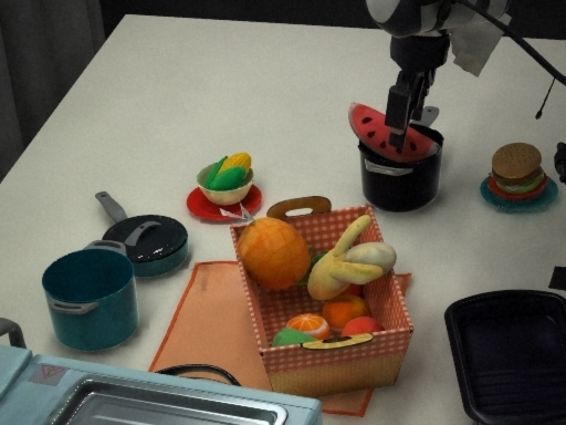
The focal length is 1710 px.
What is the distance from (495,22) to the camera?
75.74 inches

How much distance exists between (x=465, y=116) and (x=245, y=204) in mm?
380

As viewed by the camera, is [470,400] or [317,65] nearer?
[470,400]

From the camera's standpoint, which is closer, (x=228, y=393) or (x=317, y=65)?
(x=228, y=393)

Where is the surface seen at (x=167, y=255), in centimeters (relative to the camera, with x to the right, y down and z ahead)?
(-15.4, 5.7, 227.9)

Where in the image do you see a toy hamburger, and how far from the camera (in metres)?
(519,158), 2.288 metres

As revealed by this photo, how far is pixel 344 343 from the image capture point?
1909 mm

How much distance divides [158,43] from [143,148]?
0.330 metres

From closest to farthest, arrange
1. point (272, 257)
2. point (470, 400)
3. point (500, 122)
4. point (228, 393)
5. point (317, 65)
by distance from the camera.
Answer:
point (228, 393), point (470, 400), point (272, 257), point (500, 122), point (317, 65)

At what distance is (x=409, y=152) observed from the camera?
2298mm

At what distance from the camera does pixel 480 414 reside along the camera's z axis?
1.916 metres

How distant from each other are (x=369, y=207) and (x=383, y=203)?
16.0 centimetres

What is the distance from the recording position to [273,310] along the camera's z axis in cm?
214.6

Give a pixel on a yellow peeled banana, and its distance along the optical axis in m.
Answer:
(334, 270), 2.044 m

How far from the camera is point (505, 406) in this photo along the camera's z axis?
77.53 inches

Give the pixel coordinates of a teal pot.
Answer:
(108, 306)

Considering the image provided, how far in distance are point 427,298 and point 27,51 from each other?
945 mm

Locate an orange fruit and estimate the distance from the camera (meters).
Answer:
(274, 252), 2.066 meters

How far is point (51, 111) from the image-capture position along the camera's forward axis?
2884 mm

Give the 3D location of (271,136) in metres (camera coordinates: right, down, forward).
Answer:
(-0.017, -0.111, 2.519)

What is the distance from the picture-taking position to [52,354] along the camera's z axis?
83.44 inches

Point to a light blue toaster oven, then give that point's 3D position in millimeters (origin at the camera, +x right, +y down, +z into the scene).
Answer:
(50, 380), at (-238, 171, 1748)
